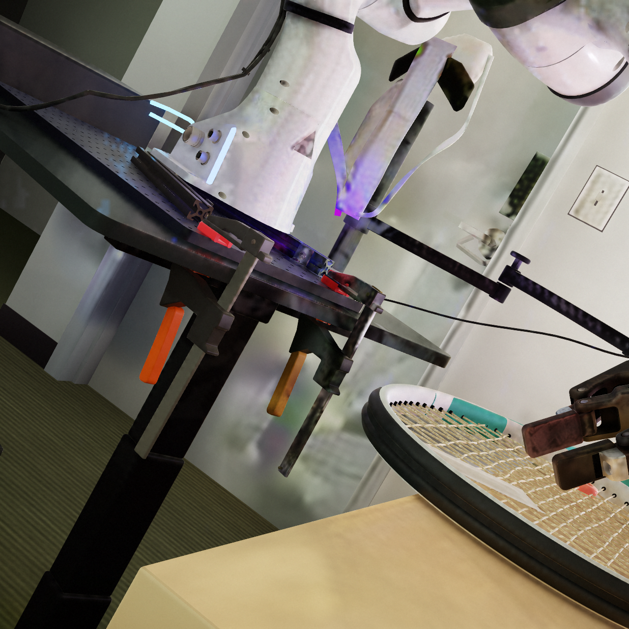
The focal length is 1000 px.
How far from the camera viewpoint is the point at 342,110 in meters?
1.237

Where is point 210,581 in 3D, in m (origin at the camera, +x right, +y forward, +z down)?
(-0.032, 0.310, 0.083)

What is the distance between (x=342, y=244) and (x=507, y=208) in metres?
1.085

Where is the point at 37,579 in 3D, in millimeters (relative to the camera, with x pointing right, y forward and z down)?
(-505, 1818, 483)

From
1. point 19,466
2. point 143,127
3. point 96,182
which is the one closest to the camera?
point 96,182

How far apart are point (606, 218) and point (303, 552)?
82.18 inches

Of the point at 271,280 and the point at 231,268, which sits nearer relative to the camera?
the point at 231,268

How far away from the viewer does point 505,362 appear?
2.391 m

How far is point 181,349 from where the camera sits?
1206 millimetres

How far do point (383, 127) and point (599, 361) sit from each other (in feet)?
3.546

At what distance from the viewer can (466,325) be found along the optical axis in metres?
2.424

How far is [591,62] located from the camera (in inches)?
37.67

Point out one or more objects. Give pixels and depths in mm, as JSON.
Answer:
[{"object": "racket", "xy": [538, 548], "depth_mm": 505}]

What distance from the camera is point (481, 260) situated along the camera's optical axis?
2.528 metres

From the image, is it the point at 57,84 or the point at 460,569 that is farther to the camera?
the point at 57,84

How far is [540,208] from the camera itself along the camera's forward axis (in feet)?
7.805

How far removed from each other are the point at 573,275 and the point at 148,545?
1156 mm

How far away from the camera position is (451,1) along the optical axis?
43.14 inches
